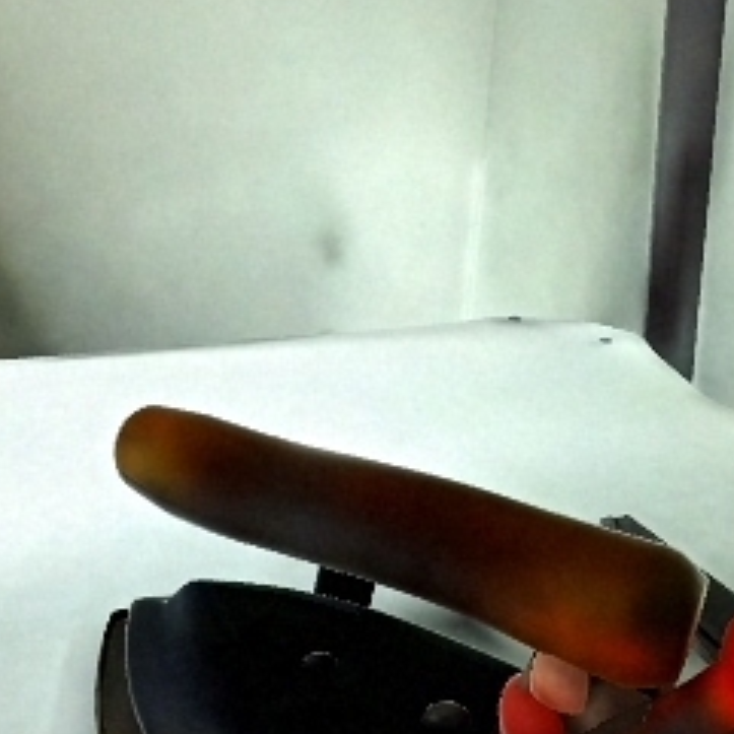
depth at the point at (x=147, y=482): 12 in
the point at (x=263, y=662) compared to the point at (x=409, y=485), nearer: the point at (x=409, y=485)
measured distance the point at (x=564, y=577) to the point at (x=263, y=662): 4 in
the point at (x=175, y=644) vs the point at (x=516, y=528) farther: the point at (x=175, y=644)
depth at the point at (x=564, y=577): 9 in
depth to the point at (x=120, y=464): 12 in
